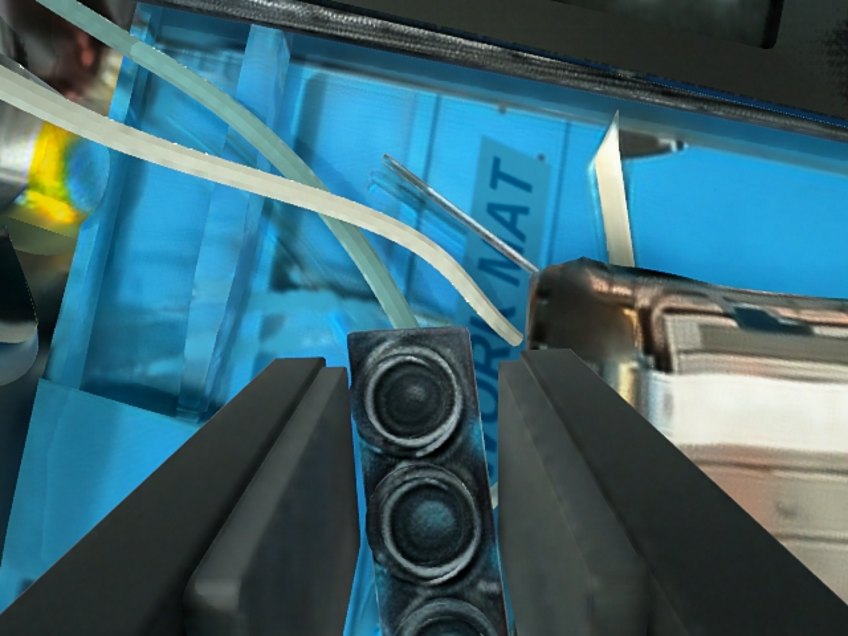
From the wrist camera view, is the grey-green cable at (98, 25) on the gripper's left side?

yes

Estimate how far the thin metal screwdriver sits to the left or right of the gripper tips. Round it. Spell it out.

right two centimetres

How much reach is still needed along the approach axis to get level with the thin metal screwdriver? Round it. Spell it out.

seven centimetres

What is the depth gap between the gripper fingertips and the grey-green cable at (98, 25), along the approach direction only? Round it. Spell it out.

seven centimetres

